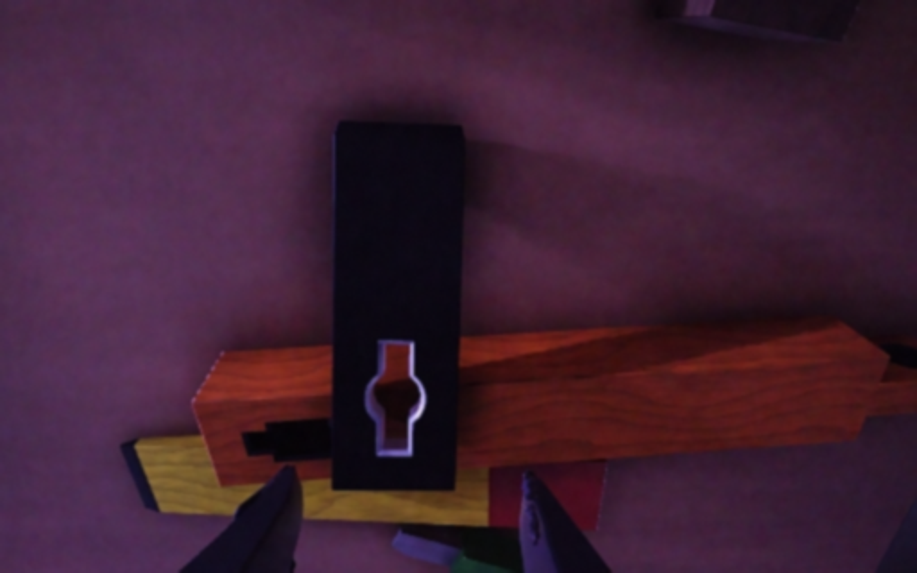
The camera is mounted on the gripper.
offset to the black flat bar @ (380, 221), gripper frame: Left 0.6 cm, then up 4.9 cm, then forward 2.4 cm
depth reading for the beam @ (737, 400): 12.2 cm
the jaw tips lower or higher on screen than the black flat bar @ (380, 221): Lower
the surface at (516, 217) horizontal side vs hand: Right
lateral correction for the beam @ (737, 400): Right
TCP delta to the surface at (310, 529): Left 3.7 cm, then down 5.7 cm, then forward 4.0 cm
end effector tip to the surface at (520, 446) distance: 3.3 cm
